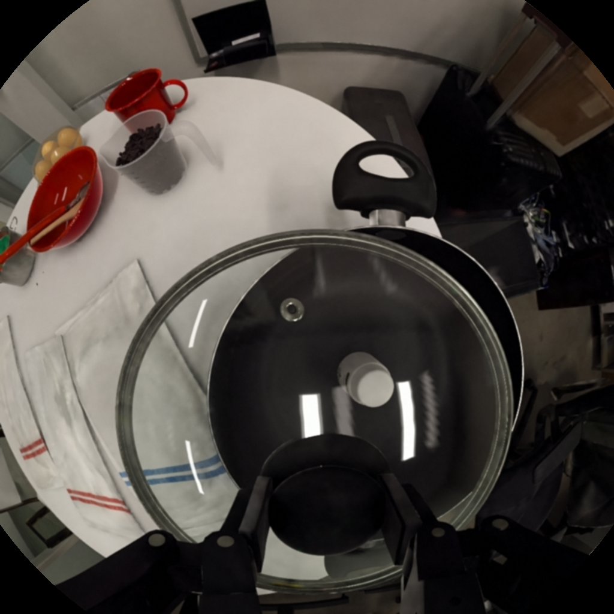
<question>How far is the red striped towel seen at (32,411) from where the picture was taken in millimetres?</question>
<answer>233mm</answer>
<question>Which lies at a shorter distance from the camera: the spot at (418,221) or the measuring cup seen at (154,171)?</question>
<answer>the measuring cup seen at (154,171)</answer>
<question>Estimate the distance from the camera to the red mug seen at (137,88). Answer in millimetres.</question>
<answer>228mm</answer>
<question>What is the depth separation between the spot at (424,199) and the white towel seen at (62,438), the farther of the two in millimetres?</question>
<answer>66mm</answer>
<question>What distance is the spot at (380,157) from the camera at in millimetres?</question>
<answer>279mm</answer>
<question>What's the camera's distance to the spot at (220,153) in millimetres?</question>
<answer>276mm</answer>
